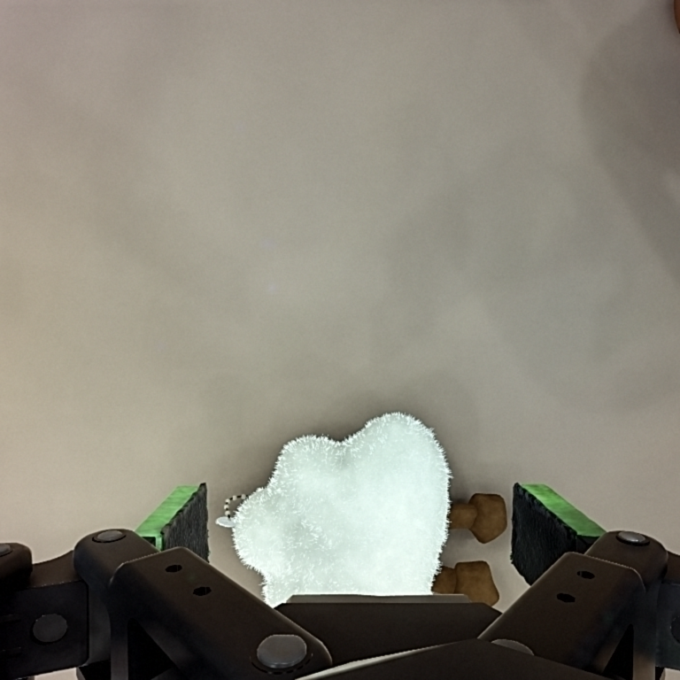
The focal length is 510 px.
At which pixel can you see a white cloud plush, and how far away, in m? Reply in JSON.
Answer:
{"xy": [392, 526], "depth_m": 0.184}

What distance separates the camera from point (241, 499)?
0.731 feet

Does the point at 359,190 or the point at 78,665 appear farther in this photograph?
the point at 359,190

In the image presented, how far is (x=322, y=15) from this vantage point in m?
0.220

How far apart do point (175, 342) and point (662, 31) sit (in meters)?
0.250

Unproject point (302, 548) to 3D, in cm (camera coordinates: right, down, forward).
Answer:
(-1.4, 7.6, 18.6)

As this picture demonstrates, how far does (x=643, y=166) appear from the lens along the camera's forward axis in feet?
0.727

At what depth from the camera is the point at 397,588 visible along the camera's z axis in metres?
0.185

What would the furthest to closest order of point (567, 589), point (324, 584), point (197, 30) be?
1. point (197, 30)
2. point (324, 584)
3. point (567, 589)

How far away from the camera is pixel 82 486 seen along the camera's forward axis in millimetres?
222

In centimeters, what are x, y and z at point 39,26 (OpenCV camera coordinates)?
(-12.9, -13.5, 22.0)

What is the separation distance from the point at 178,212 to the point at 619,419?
0.696 ft

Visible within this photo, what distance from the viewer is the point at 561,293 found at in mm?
222

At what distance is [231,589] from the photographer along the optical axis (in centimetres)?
7.1

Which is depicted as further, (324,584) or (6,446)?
(6,446)

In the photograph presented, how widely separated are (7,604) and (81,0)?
23.9 cm

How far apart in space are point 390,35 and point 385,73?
1.6 cm

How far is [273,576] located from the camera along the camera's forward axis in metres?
0.194
